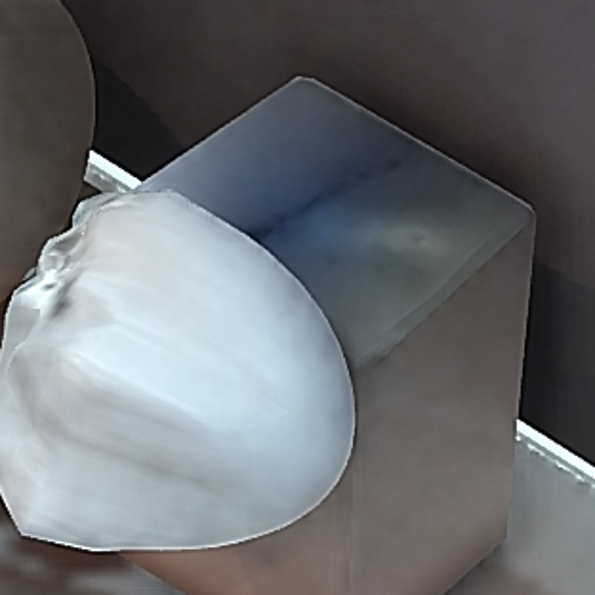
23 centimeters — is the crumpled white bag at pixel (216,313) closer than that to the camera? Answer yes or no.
no

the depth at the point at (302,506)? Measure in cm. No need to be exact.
~55 centimeters

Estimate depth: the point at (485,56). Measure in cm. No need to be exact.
~60 centimeters

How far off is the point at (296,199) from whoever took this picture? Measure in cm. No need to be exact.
~60 centimeters

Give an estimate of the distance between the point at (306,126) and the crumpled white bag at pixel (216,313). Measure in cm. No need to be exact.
~8 centimeters

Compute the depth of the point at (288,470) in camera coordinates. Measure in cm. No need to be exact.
~55 centimeters

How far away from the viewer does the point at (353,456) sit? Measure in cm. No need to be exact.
~58 centimeters

